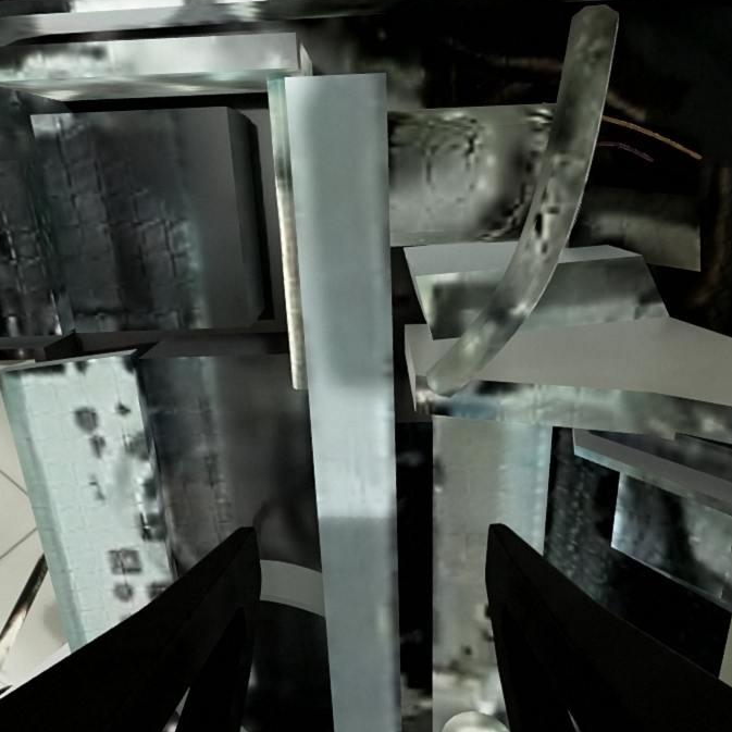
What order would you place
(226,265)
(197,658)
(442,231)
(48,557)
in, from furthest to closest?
(48,557) → (226,265) → (442,231) → (197,658)

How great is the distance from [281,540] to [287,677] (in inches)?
2.26

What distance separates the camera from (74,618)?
18.9 centimetres

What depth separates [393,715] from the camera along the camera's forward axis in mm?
112

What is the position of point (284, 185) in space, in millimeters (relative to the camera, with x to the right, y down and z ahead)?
(-21, -46, 147)

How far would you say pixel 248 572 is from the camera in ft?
0.339

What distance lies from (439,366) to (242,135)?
0.095m

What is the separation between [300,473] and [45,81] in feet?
0.397

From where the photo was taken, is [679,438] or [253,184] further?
[253,184]

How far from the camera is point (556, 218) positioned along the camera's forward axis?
0.300 ft

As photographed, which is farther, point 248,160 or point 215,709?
point 248,160

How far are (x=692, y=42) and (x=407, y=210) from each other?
0.116 meters

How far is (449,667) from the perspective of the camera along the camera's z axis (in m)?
0.191

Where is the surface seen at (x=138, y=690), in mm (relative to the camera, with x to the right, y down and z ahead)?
(-24, 34, 60)

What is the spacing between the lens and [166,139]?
0.148 meters

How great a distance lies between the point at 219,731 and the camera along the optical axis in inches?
3.46

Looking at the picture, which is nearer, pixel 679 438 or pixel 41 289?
pixel 679 438

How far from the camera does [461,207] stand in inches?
4.21

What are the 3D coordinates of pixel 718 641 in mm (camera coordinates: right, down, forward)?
(83, 65, 134)

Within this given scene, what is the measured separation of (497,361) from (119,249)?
0.106m

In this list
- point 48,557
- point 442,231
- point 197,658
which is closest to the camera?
point 197,658

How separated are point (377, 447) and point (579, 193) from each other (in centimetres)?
5.2

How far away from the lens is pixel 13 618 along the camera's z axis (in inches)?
26.42
